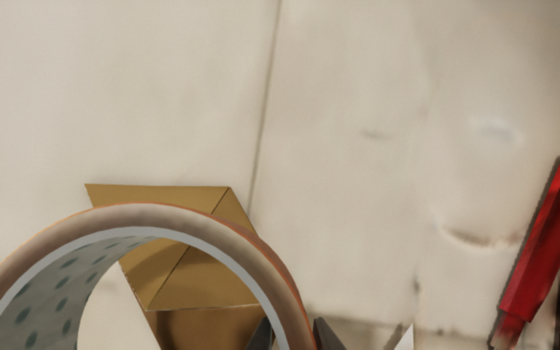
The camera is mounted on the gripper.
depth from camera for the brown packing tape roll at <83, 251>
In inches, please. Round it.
4 in.
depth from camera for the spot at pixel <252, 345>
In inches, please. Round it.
4 in.
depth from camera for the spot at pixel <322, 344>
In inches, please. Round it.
4 in.
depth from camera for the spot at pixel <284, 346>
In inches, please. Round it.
4 in.
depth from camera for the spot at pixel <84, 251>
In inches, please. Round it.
4 in.
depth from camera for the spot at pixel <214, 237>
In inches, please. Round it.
4 in.
